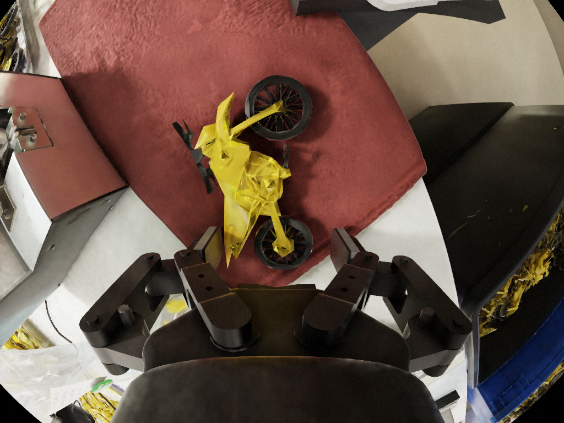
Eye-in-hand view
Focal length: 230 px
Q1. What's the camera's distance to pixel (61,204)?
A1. About 3.2 inches.

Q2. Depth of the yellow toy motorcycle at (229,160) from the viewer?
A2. Maybe 4.8 inches.

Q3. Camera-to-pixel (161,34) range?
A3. Approximately 4.4 inches.

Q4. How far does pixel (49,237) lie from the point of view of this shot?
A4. Close to 3.1 inches.

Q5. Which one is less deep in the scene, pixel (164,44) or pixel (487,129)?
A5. Should be pixel (164,44).

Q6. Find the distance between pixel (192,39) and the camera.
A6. Its depth is about 4.5 inches.

